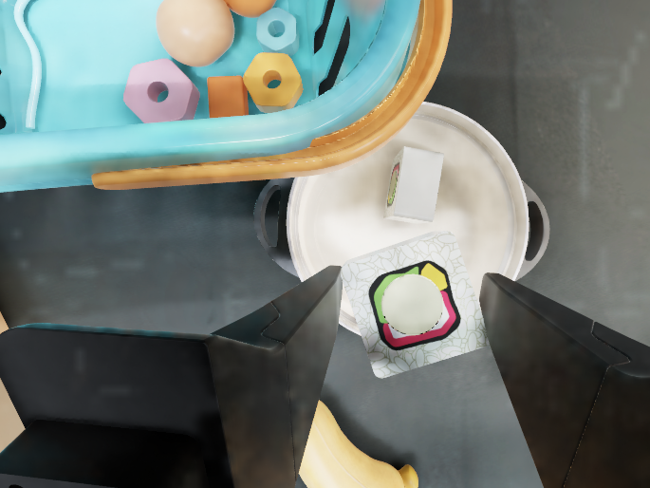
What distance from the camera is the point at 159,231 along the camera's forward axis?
0.220 m

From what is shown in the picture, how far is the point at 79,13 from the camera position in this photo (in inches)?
8.55

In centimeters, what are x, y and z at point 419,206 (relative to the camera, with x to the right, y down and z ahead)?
(5.0, -2.0, 17.8)

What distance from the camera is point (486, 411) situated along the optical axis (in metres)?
0.220

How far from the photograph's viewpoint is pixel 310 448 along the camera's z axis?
19.2 cm

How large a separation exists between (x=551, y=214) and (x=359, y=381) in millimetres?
165

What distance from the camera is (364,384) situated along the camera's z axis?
22.1 cm

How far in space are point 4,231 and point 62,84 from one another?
0.096m

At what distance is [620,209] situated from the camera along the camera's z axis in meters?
0.219

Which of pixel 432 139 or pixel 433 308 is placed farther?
pixel 432 139

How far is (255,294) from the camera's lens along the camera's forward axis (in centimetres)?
22.1

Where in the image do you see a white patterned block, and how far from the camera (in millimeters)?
(406, 318), 104 millimeters

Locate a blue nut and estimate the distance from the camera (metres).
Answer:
(288, 41), 0.202 metres

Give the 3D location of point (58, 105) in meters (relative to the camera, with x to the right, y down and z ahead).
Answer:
(-0.160, -0.084, 0.218)

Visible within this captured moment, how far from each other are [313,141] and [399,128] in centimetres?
2.5

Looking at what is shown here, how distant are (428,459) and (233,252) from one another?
0.181 meters

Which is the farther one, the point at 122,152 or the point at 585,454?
the point at 122,152

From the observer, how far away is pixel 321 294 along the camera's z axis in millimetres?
84

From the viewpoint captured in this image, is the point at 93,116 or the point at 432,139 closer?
the point at 432,139
